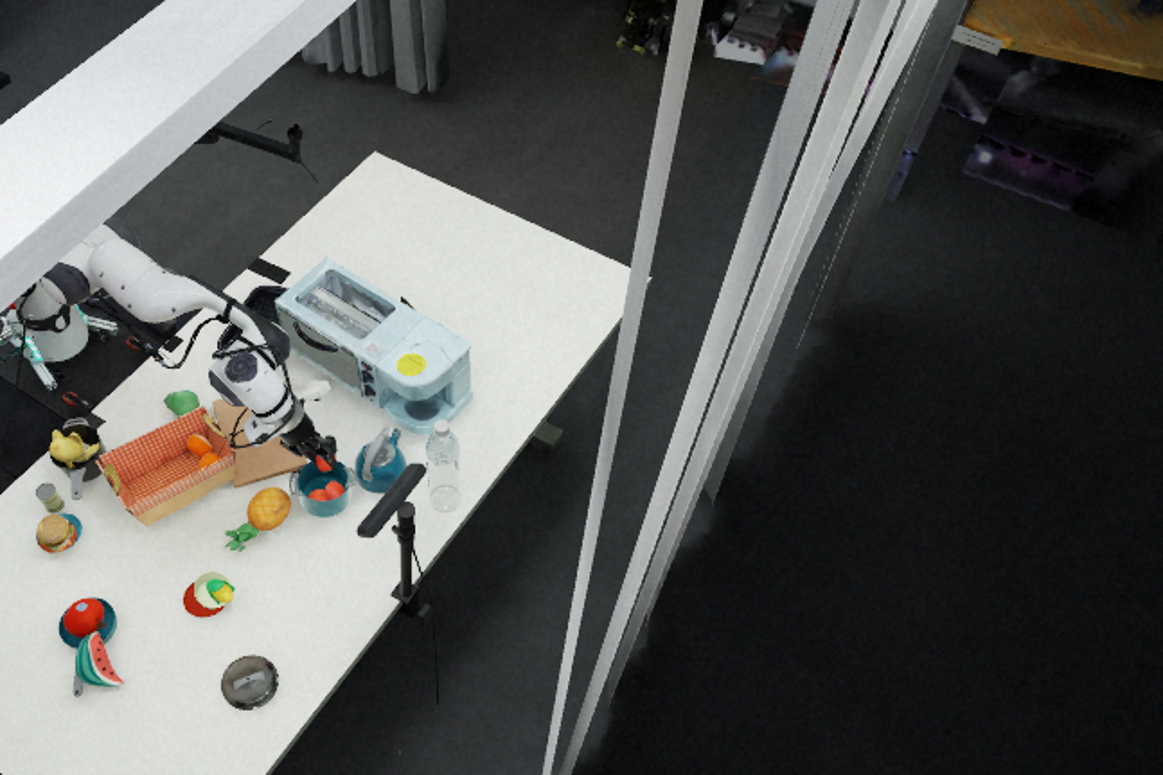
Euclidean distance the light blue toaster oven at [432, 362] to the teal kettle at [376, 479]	0.9 ft
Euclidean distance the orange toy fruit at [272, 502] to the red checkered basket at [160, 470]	1.0 ft
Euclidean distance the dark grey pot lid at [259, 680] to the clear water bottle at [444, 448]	2.0 ft
